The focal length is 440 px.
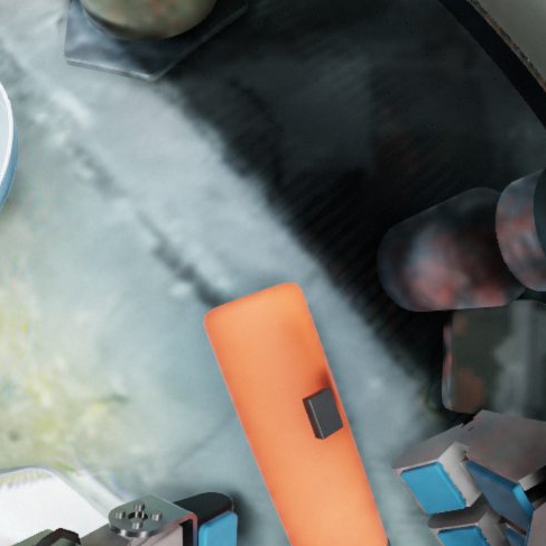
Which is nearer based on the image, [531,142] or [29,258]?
[29,258]

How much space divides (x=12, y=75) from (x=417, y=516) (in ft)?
0.930

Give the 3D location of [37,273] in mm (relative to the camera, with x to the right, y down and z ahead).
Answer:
(-95, -1, 160)

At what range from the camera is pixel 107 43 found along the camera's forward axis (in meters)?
0.171

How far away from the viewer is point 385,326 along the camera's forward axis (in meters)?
0.185

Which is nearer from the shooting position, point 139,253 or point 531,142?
point 139,253

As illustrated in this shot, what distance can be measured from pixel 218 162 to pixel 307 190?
0.040 m

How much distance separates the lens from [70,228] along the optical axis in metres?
0.164

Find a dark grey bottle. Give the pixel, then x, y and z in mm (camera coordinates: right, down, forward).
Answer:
[471, 259], at (61, -5, 126)

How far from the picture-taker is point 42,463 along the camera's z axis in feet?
0.493

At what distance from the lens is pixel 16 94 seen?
16.6cm

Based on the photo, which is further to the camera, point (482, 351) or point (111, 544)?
point (482, 351)

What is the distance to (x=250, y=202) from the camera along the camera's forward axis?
0.591 feet

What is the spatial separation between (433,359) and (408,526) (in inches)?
3.23

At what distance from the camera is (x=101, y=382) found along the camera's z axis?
16.0 centimetres

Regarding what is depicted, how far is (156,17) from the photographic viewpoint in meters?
0.155

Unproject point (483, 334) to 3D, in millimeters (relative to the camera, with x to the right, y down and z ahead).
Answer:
(99, 28, 188)

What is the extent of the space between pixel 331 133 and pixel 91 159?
10.6cm
